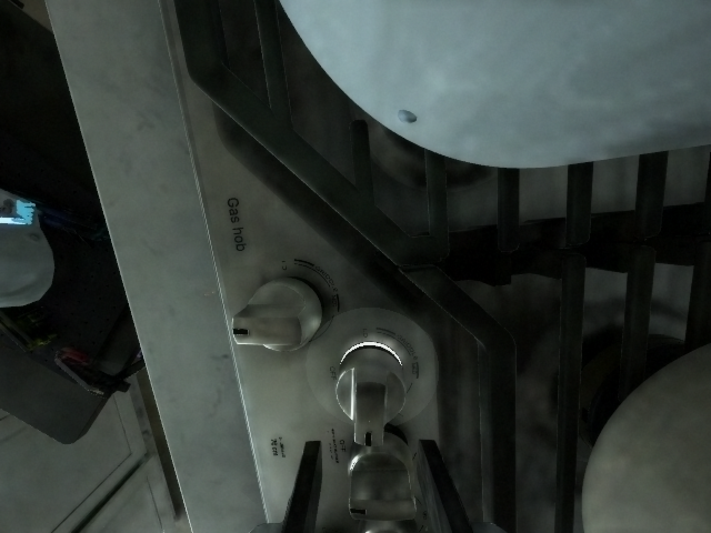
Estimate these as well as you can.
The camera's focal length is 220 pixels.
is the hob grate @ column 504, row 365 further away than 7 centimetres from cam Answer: yes
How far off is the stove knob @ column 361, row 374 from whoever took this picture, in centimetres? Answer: 12 centimetres
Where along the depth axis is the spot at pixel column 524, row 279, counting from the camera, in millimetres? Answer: 179 millimetres
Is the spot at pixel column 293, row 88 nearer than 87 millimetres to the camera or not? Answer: no
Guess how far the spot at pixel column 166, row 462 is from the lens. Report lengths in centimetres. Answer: 128 centimetres
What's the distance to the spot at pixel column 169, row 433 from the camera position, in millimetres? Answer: 178 millimetres
